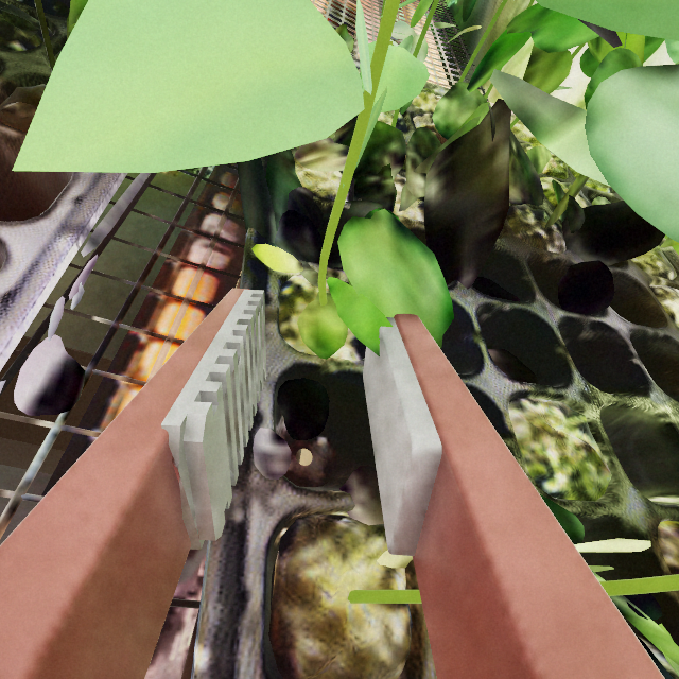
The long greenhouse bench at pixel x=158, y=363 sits 145 mm from the camera.
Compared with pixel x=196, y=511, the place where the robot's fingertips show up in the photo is higher.
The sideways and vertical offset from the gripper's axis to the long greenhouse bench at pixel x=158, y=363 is 64 mm to the left and 40 mm down.
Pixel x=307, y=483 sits 136 mm from the camera.
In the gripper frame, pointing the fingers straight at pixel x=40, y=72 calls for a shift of 115 mm to the left and 63 mm up.
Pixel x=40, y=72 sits 147 mm from the camera.
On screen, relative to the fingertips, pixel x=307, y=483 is lower.
